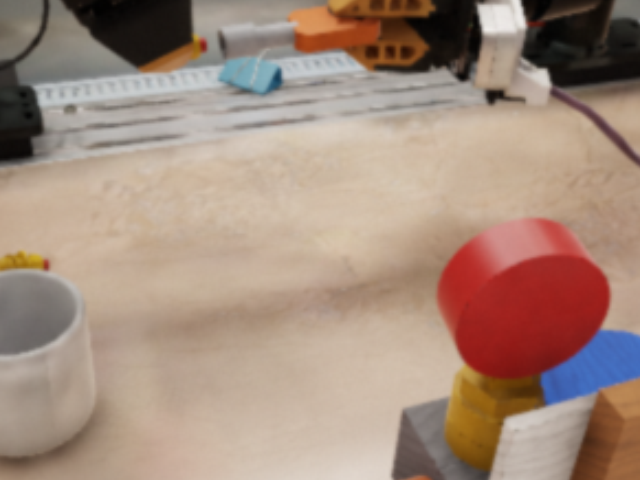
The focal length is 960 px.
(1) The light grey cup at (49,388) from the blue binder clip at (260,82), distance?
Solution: 436 mm.
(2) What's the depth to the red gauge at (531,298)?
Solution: 275 mm.
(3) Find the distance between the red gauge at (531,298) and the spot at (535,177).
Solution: 526 mm.
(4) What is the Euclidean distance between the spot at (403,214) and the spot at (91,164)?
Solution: 249 mm.
